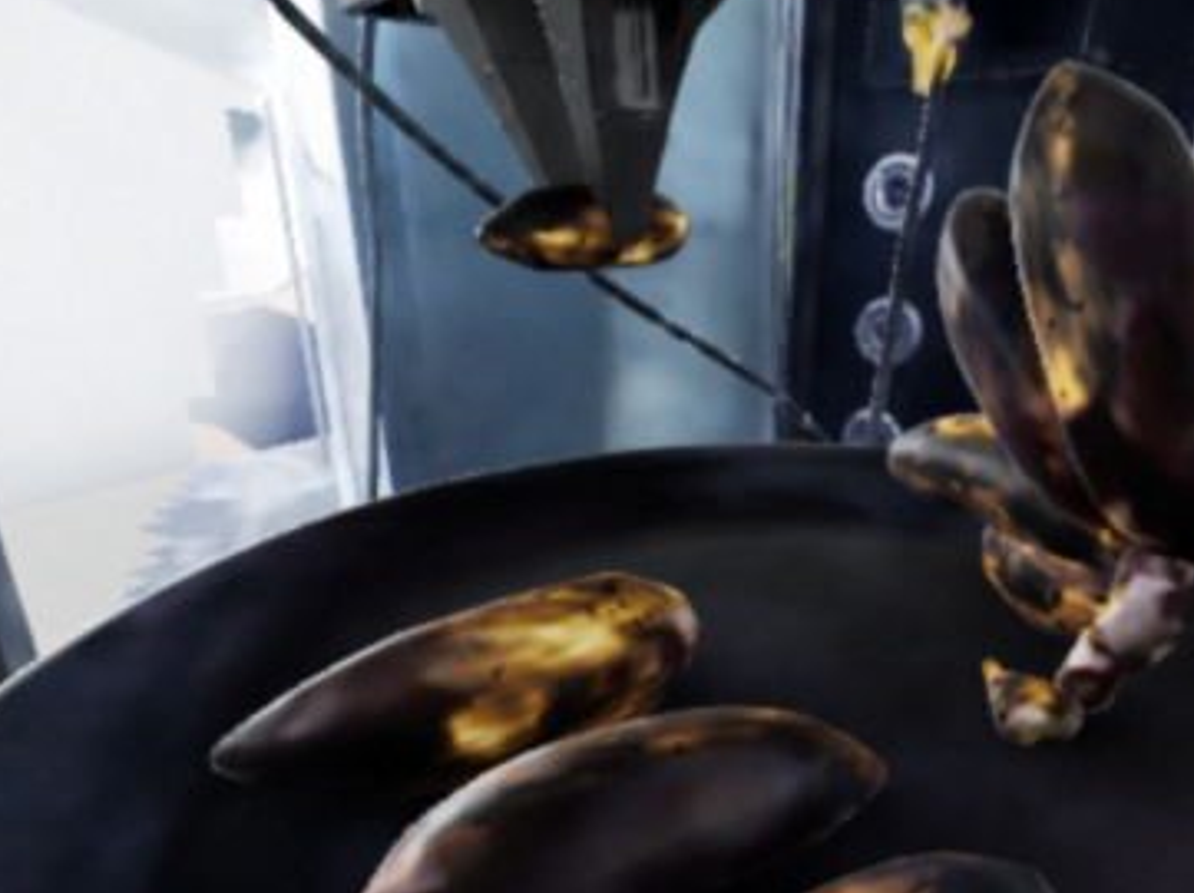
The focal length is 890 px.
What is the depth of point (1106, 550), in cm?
17.4
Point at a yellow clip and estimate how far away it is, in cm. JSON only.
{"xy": [927, 24], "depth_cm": 50.3}
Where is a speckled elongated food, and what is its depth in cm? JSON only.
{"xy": [411, 725], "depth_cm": 14.0}
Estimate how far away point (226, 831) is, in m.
0.14
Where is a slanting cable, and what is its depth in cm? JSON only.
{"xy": [391, 107], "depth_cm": 31.2}
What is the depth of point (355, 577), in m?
0.21
